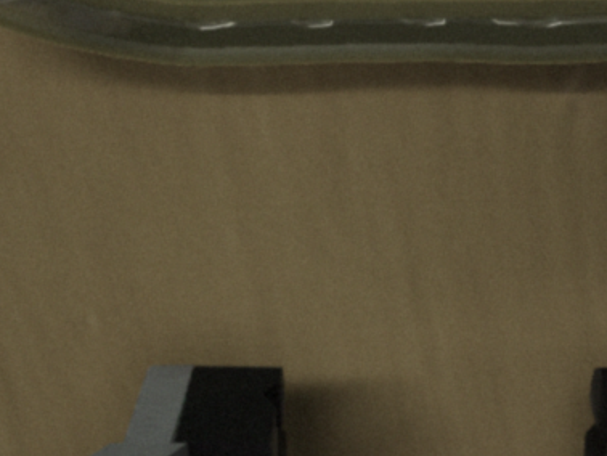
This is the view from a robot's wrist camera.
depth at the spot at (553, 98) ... 14.2cm
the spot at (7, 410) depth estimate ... 16.0cm
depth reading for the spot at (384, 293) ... 15.1cm
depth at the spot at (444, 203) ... 14.7cm
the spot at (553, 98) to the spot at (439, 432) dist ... 4.8cm
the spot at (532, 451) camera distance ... 15.8cm
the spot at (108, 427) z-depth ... 16.0cm
